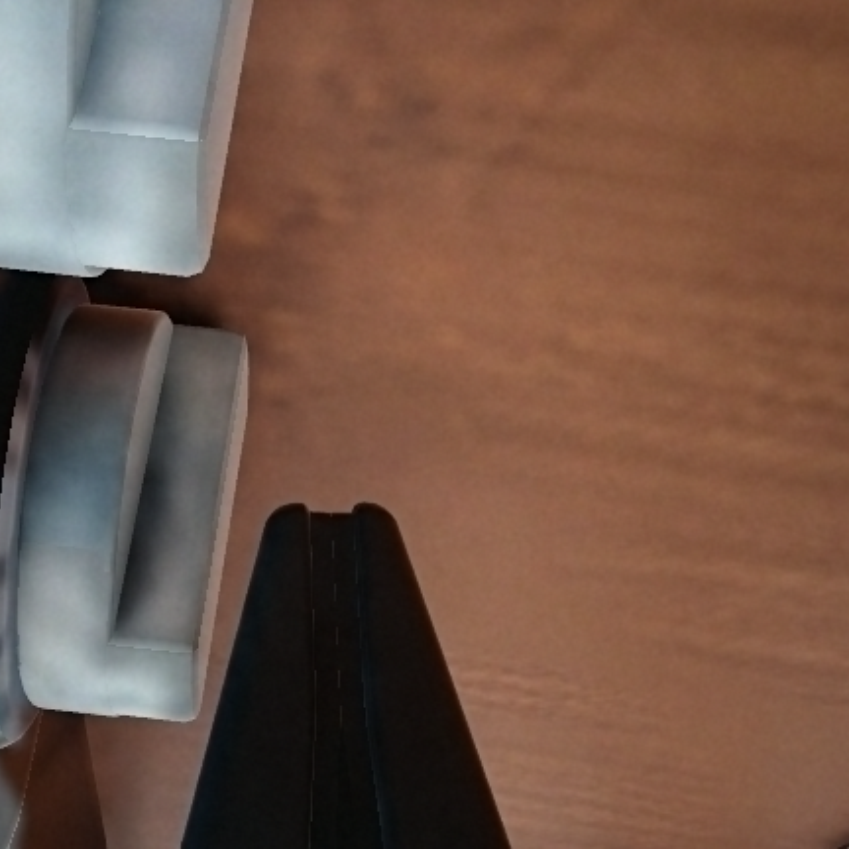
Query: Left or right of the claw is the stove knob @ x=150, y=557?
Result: left
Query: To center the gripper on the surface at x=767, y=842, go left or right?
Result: right
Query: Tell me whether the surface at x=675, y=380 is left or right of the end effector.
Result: right
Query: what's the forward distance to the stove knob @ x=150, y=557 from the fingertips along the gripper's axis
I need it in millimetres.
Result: 19 mm
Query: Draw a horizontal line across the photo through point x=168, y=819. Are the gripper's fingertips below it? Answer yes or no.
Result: no
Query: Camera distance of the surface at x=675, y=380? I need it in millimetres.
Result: 130 mm
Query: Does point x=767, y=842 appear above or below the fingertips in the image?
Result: below
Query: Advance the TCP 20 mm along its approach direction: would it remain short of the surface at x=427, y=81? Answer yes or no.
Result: yes
